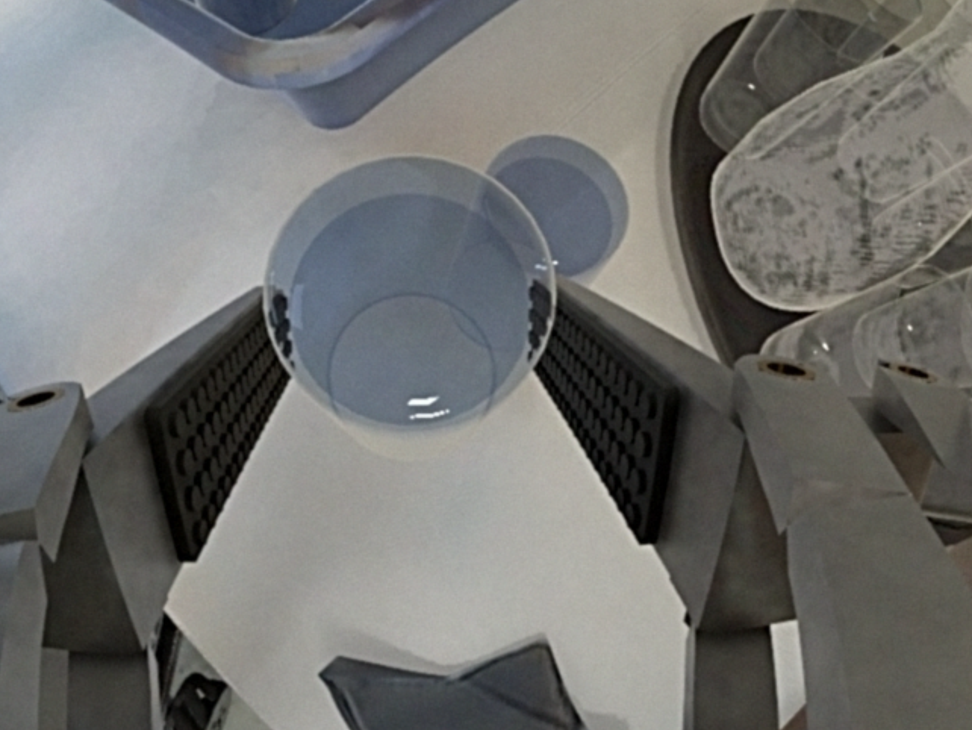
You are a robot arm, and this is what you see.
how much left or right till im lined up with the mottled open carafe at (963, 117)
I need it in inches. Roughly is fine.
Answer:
Right: 8 in.
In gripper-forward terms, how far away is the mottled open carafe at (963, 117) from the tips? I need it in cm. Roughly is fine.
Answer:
3 cm.
